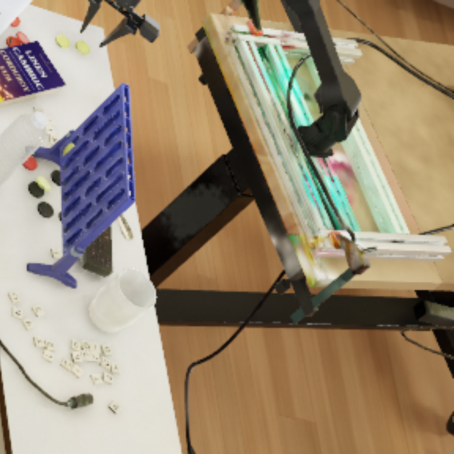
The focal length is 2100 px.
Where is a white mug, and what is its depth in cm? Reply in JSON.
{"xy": [120, 309], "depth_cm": 357.4}
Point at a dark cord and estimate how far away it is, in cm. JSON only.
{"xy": [76, 399], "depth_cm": 347.5}
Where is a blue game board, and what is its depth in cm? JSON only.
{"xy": [104, 175], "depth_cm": 357.0}
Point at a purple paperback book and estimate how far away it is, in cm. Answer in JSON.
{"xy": [27, 66], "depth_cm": 385.5}
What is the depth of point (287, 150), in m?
3.971
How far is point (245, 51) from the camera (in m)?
4.072
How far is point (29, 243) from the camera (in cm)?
364.5
